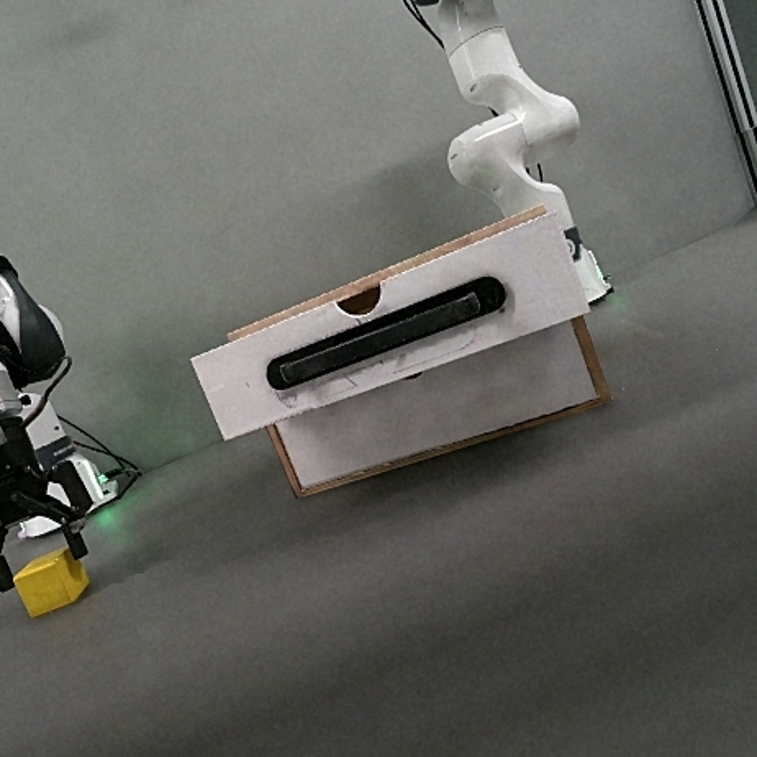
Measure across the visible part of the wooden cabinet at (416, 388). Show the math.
Actual size ≈ 20.2 cm
Edges: (369, 275), (443, 453)
Size in the image = √((443 − 369)² + (453 − 275)²) = 193 px
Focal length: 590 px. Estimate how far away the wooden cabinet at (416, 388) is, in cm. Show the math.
Depth = focal length × actual size ÷ size in the image = 590 × 20.2 ÷ 193 = 61.8 cm
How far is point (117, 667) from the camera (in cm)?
44.1
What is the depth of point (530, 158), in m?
1.104
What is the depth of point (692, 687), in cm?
23.0
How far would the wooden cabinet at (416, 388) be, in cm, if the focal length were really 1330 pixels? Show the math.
Depth = focal length × actual size ÷ size in the image = 1330 × 20.2 ÷ 193 = 139.2 cm
